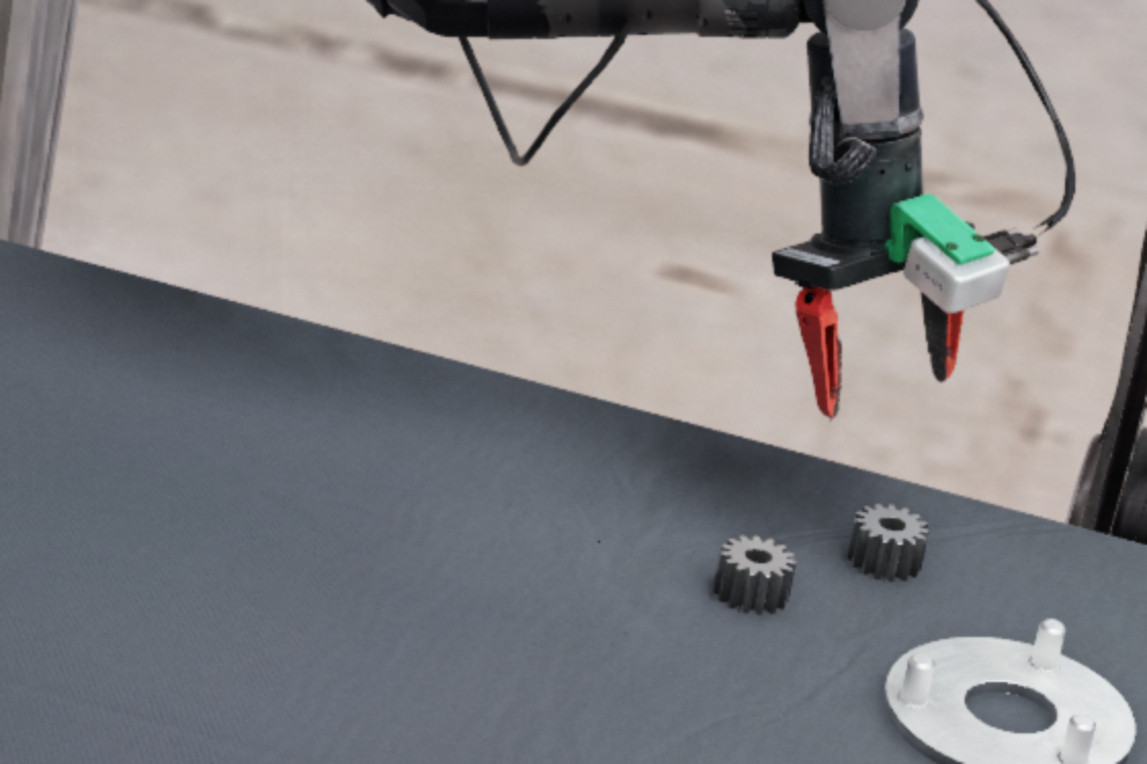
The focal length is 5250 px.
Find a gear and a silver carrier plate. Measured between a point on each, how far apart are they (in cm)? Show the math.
Gear: at (881, 554), depth ≈ 293.5 cm
Silver carrier plate: at (1096, 707), depth ≈ 285.1 cm
Gap across the image ≈ 14.0 cm
Depth gap = 293.5 - 285.1 = 8.4 cm
Straight-line distance = sqrt(gap across the image^2 + depth gap^2) = sqrt(14.0^2 + 8.4^2) = 16.3 cm
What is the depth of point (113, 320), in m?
3.054
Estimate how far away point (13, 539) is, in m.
2.832
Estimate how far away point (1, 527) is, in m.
2.841
